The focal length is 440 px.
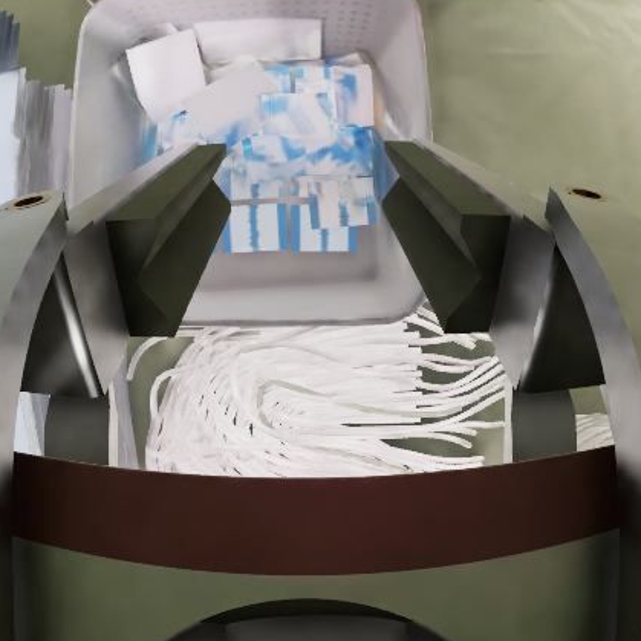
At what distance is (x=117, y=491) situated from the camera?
1.8 centimetres

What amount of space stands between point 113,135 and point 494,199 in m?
0.162

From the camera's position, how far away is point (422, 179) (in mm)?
75

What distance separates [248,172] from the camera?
19.3 centimetres

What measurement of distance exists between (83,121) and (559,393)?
0.564 ft

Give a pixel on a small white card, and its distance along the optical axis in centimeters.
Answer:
(155, 68), 16.5 centimeters

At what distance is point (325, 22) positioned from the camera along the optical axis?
15.9 centimetres

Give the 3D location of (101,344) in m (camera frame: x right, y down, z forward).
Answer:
(-0.029, 0.004, 0.055)

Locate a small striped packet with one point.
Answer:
(326,201)

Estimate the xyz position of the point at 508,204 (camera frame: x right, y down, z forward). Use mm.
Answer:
(27, -16, 59)

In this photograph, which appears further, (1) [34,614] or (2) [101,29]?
(2) [101,29]

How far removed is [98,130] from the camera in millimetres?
150

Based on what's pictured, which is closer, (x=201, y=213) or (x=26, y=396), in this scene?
(x=201, y=213)

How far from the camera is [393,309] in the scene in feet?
0.527

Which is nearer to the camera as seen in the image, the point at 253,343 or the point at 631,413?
the point at 631,413

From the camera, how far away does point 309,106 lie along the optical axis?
0.185 metres

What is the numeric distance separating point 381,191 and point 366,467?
13.9 centimetres

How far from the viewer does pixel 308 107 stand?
0.186m

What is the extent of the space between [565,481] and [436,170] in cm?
7.1
